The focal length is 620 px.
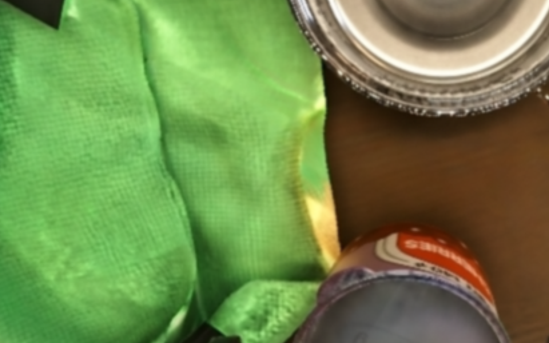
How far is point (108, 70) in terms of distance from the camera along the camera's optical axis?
0.233 metres

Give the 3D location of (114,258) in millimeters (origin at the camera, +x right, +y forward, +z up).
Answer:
(-54, 246, -31)

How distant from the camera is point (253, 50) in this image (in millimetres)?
222

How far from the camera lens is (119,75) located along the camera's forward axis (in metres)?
0.232

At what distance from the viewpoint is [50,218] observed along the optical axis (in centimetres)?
24.7

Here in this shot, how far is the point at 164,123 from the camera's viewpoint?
0.233 metres

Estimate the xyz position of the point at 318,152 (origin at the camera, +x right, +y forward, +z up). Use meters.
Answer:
(0.017, 0.224, 0.007)

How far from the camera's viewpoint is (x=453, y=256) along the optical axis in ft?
0.644

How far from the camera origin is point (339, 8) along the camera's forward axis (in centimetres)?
21.3

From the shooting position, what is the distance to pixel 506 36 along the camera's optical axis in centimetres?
20.1

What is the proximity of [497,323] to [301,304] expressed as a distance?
0.082 m

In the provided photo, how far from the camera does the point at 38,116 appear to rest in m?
0.244

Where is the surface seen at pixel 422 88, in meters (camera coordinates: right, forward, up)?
(0.051, 0.208, 0.029)

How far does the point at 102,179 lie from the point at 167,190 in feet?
0.074
